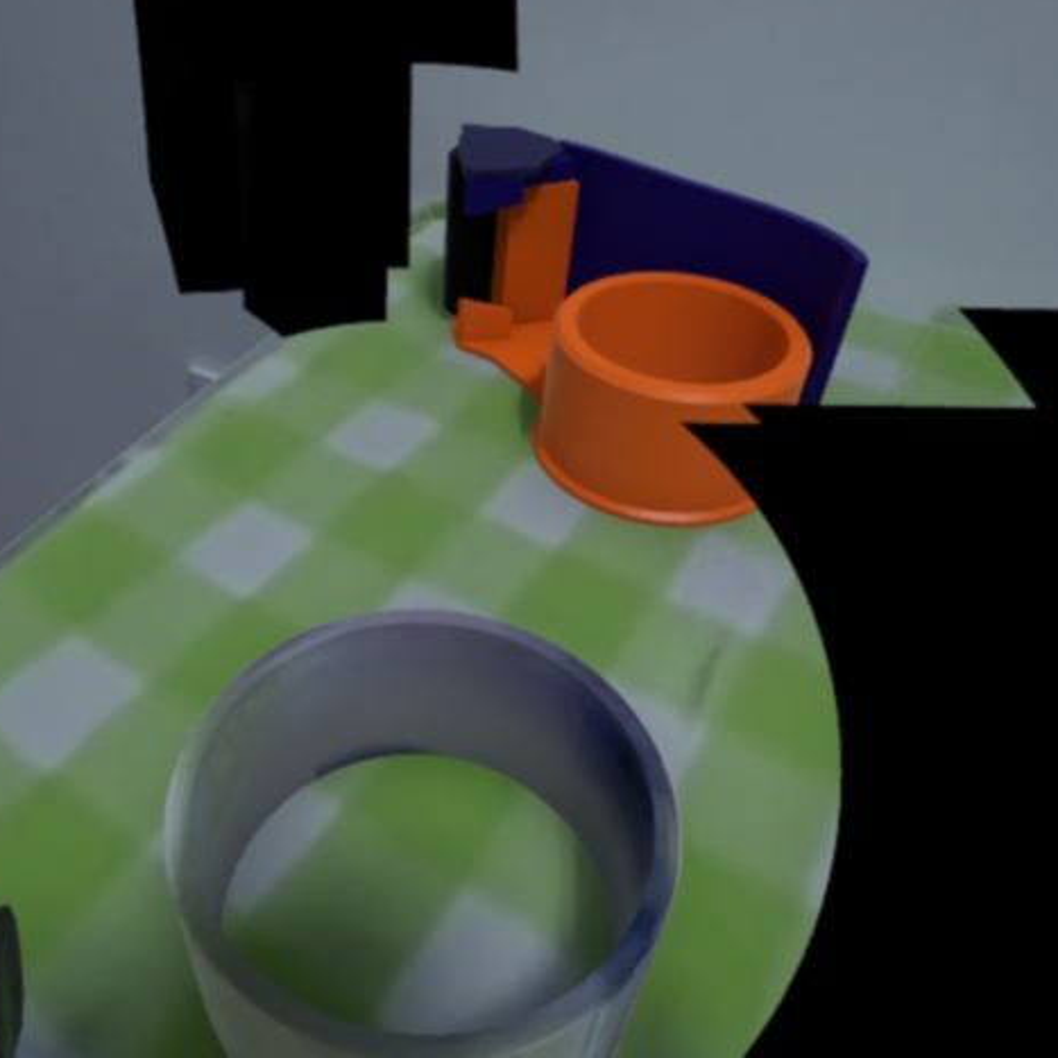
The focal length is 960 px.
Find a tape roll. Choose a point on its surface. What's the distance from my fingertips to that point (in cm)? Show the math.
Where the fingertips would meet: pixel (463, 967), depth ≈ 10.1 cm
Tape roll: pixel (320, 707), depth ≈ 19.7 cm
Forward = object depth - fingertip depth = 19.7 - 10.1 = 9.6 cm
Right of the fingertips ≈ -2.3 cm
Down from the fingertips ≈ -0.8 cm
Straight-line distance = √(forward² + right² + down²) = √(9.6² + (-2.3)² + (-0.8)²) = 9.9 cm
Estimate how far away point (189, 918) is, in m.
0.143
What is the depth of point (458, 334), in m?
0.348
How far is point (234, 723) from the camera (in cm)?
17.6
